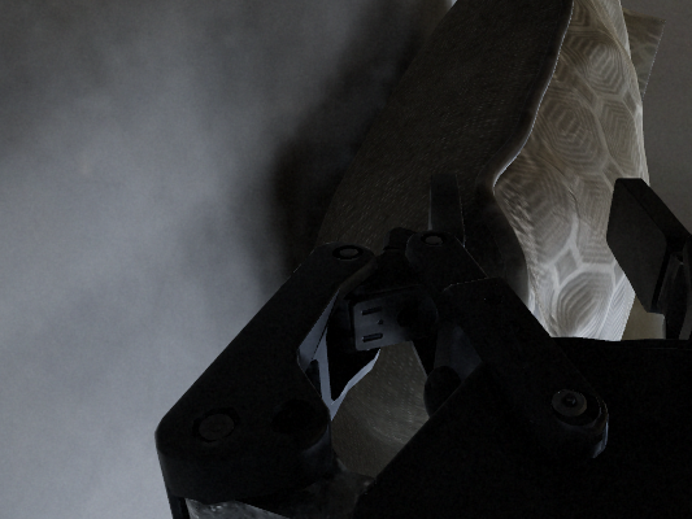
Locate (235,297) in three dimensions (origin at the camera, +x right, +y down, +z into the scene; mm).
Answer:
(-36, 12, 203)

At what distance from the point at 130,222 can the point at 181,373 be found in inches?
2.19

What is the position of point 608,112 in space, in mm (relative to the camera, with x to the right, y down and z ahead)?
(119, -67, 248)

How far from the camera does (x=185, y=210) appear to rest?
0.160 m

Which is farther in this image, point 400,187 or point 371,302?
point 400,187

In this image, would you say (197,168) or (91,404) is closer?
(91,404)

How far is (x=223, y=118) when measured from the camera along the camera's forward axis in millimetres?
173

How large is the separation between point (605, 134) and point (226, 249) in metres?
0.165

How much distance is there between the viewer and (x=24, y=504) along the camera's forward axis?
0.126 meters

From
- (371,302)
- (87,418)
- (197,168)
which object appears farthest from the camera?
(197,168)

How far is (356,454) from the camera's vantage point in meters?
0.300

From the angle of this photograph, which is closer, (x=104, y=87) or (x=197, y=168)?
(x=104, y=87)

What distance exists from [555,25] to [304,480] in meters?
0.249

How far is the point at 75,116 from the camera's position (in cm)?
11.8

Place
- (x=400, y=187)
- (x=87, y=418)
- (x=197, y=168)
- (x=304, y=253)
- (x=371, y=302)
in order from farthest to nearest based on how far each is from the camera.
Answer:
(x=304, y=253) > (x=400, y=187) > (x=197, y=168) > (x=87, y=418) > (x=371, y=302)

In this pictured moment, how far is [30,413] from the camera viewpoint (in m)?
0.122

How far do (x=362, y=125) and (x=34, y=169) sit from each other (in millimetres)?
228

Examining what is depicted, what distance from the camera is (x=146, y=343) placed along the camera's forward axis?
0.155m

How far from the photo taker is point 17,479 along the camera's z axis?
12.3 centimetres

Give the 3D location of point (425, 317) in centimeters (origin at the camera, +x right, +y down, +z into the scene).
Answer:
(1.7, 1.2, 12.5)

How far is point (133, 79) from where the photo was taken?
133mm

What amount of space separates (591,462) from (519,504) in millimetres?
12

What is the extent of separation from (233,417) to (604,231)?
18.0cm
